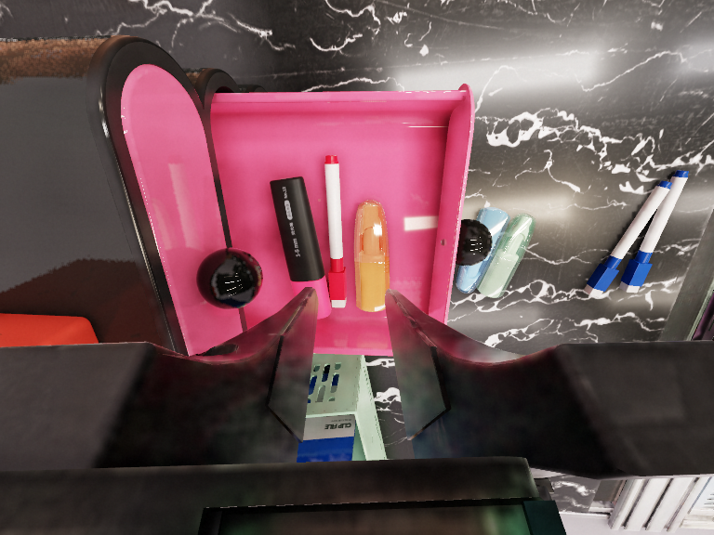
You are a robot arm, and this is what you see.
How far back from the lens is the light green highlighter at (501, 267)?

11.4in

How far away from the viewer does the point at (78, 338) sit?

4.7in

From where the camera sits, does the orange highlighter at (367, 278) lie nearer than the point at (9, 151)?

no

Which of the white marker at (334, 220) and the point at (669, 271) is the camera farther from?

the point at (669, 271)

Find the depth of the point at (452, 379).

2.7in

